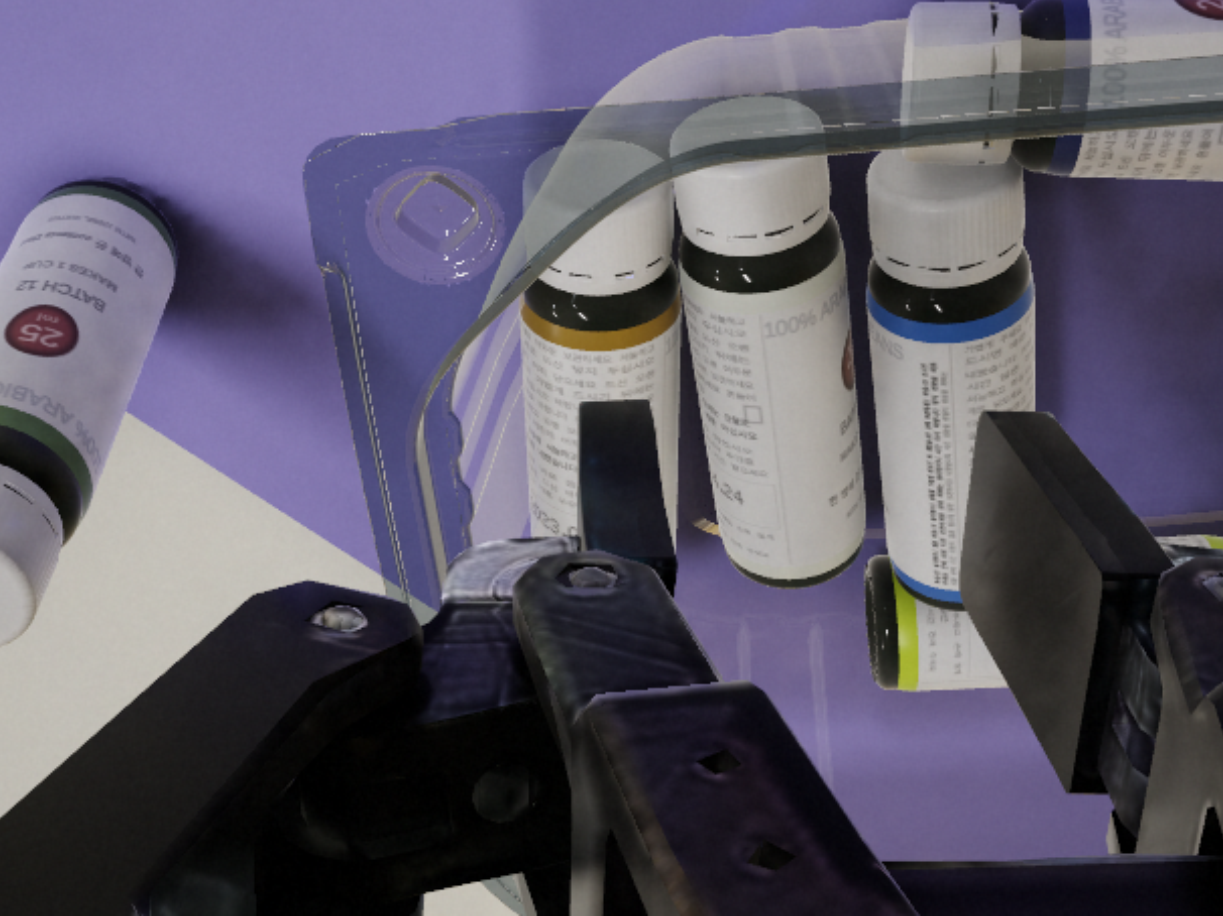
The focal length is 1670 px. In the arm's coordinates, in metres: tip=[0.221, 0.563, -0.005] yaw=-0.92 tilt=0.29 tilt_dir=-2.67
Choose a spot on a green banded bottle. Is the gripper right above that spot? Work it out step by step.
Green banded bottle: at (73, 291)
Where the gripper would land: (767, 170)
Gap right in the picture ≈ -0.094 m
Gap up in the picture ≈ -0.020 m
Picture right, in the arm's axes = (cos(yaw), sin(yaw)) = (cos(-0.92), sin(-0.92)) = (0.606, -0.796)
Picture up, in the arm's axes = (-sin(yaw), cos(yaw)) = (0.796, 0.606)
Move = gap right × picture right + gap up × picture up = -0.094 × (0.606, -0.796) + (-0.020) × (0.796, 0.606) = (-0.073, 0.063) m
Goal = tip + move = (0.221, 0.563) + (-0.073, 0.063) = (0.148, 0.626) m
Distance to move = √((-0.073)² + 0.063²) = 0.096 m
Lined up (within 0.02 m)? 0.096 ≥ 0.02, so no
